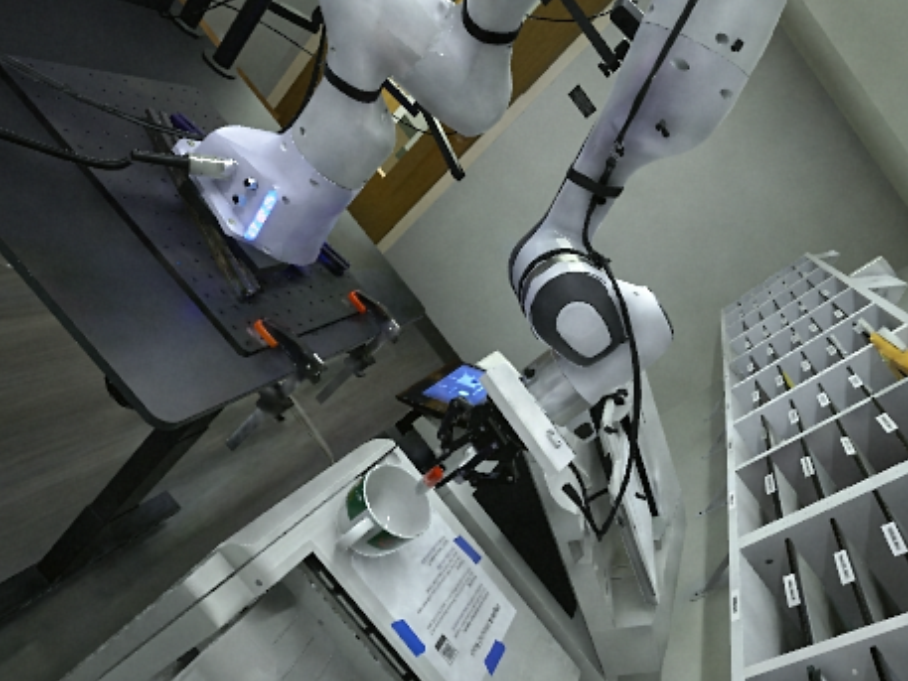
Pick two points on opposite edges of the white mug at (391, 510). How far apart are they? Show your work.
Actual span ≈ 13.5 cm
Edges: (338, 510), (430, 510)
Apparent span = 430 − 338 = 92 px
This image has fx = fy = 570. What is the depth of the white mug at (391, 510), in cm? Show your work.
Depth = focal length × actual span ÷ apparent span = 570 × 13.5 ÷ 92 = 83.6 cm
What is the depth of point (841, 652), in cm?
56.0
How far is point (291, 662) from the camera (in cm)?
72.9
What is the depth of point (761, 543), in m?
0.812
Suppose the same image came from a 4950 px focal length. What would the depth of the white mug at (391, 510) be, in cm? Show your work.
Depth = focal length × actual span ÷ apparent span = 4950 × 13.5 ÷ 92 = 726.4 cm
